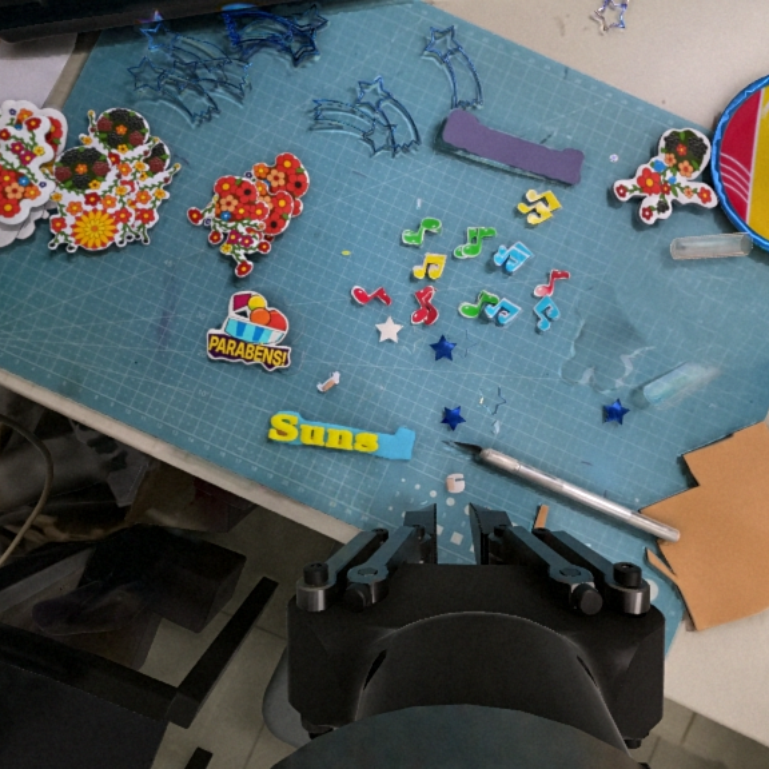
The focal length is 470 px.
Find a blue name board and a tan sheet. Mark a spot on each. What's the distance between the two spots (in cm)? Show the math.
Blue name board: pixel (386, 445), depth ≈ 27.1 cm
Tan sheet: pixel (717, 529), depth ≈ 27.0 cm
Gap across the image ≈ 19.5 cm
Depth gap = 27.1 - 27.0 = 0.1 cm
Total distance = sqrt(gap across the image^2 + depth gap^2) = sqrt(19.5^2 + 0.1^2) = 19.5 cm
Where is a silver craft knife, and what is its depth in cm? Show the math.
Position in the image: (602, 502)
Edge pixels: (458, 441), (679, 538)
Size in pixels = sqrt((679 - 458)^2 + (538 - 441)^2) = 241 px
True size ≈ 13.4 cm
Distance = focal length * true size / size in pixels = 470 * 13.4 / 241 = 26.1 cm
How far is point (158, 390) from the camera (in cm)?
27.4
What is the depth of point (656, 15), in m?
0.28
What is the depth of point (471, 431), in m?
0.28
